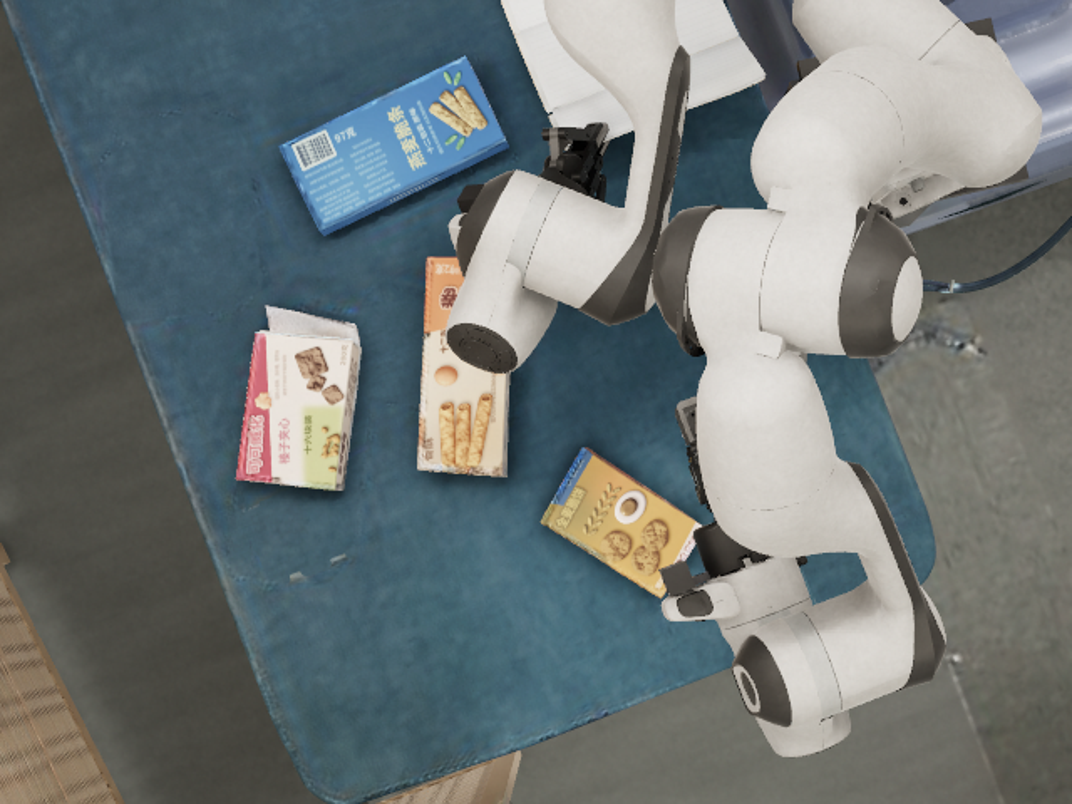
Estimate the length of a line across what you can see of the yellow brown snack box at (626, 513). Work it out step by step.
True size ≈ 8.9 cm
Edges: (598, 559), (645, 485)
Apparent size = √((645 - 598)² + (559 - 485)²) = 88 px
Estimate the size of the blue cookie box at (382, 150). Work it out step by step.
True size ≈ 21.4 cm
Edges: (300, 191), (488, 100)
Apparent size = √((488 - 300)² + (191 - 100)²) = 209 px
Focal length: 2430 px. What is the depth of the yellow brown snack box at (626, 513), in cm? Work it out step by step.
Distance = focal length × true size / apparent size = 2430 × 8.9 / 88 = 245.8 cm
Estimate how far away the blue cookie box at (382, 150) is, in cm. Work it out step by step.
Distance = focal length × true size / apparent size = 2430 × 21.4 / 209 = 248.8 cm
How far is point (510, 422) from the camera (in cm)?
249.8
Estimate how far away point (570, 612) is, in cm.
248.6
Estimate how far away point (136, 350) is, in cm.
251.2
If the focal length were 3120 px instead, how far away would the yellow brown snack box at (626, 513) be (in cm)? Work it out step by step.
Distance = focal length × true size / apparent size = 3120 × 8.9 / 88 = 315.5 cm
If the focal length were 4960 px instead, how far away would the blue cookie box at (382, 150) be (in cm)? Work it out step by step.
Distance = focal length × true size / apparent size = 4960 × 21.4 / 209 = 507.9 cm
